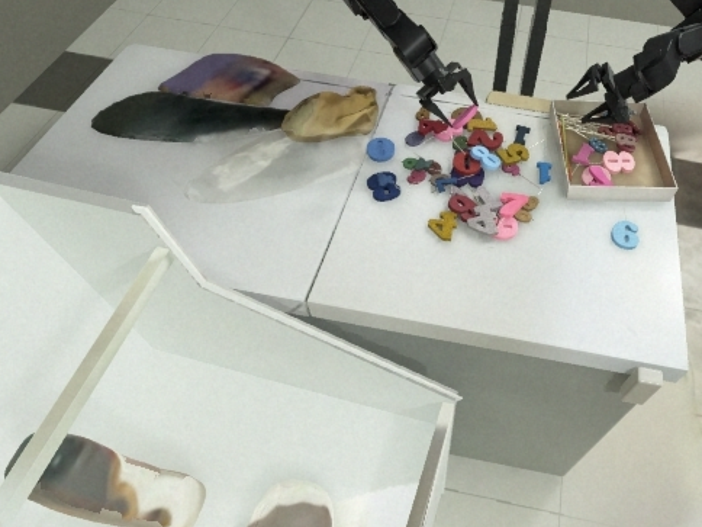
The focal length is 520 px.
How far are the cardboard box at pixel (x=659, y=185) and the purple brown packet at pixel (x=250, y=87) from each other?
102.8 centimeters
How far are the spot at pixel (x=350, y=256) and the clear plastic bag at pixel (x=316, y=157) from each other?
27.7 centimeters
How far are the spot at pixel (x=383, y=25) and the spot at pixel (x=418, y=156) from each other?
29.4 centimeters
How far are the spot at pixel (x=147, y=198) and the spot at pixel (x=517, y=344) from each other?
84.2 centimeters
